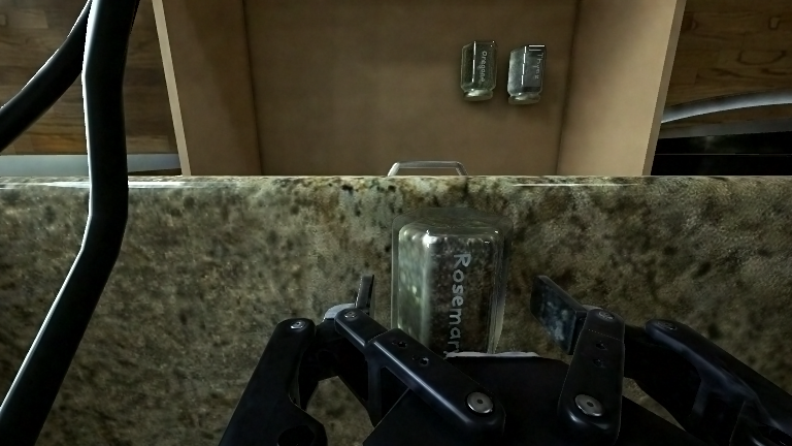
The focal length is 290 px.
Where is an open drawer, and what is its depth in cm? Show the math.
Location: (420, 165)
Edge pixels: (391, 168), (463, 168)
Apparent span = 463 - 391 = 72 px
Physical span ≈ 7.2 cm
Depth = focal length * physical span / apparent span = 290 * 7.2 / 72 = 29.0 cm
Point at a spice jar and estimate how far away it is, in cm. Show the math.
Location: (485, 55)
Edge pixels: (461, 66), (496, 66)
Apparent span = 496 - 461 = 35 px
Physical span ≈ 6.3 cm
Depth = focal length * physical span / apparent span = 290 * 6.3 / 35 = 52.2 cm
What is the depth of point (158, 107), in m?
1.03
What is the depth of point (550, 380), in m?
0.08
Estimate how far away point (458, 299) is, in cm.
13.3
